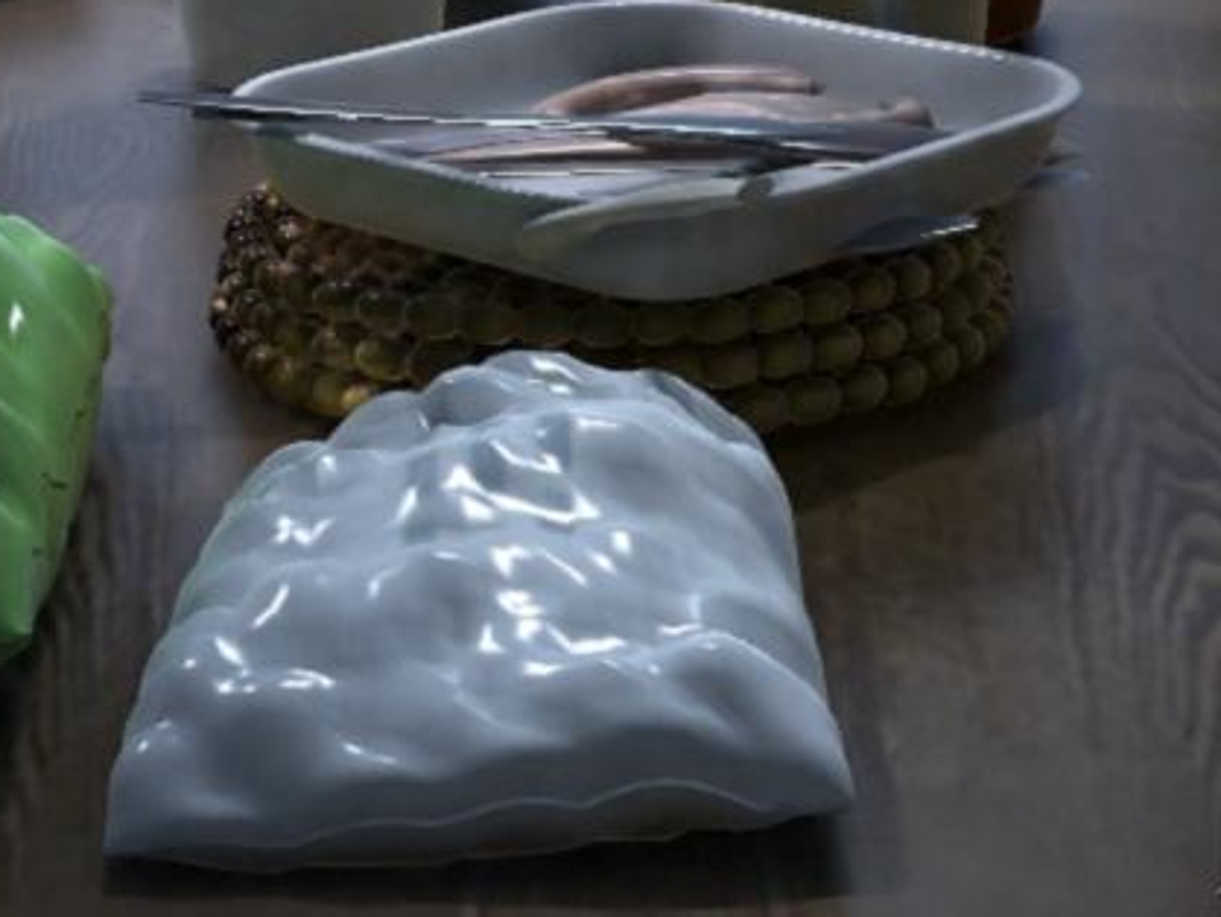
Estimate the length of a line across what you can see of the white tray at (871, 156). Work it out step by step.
True span ≈ 17.5 cm
Edge pixels: (254, 150), (1080, 150)
Apparent span = 1080 - 254 = 826 px
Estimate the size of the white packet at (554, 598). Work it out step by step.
True span ≈ 9.9 cm
Edge pixels: (160, 642), (800, 572)
Apparent span = √((800 - 160)² + (642 - 572)²) = 644 px
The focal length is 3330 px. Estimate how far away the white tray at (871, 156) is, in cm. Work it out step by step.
Depth = focal length · true span / apparent span = 3330 · 17.5 / 826 = 70.6 cm
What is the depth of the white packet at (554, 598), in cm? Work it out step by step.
Depth = focal length · true span / apparent span = 3330 · 9.9 / 644 = 51.2 cm
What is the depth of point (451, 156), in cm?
70.1
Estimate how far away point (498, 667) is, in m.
0.477
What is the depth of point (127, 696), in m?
0.531
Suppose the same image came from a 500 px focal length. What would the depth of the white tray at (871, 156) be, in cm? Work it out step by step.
Depth = focal length · true span / apparent span = 500 · 17.5 / 826 = 10.6 cm
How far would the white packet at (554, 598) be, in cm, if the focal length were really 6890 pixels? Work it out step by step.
Depth = focal length · true span / apparent span = 6890 · 9.9 / 644 = 105.9 cm
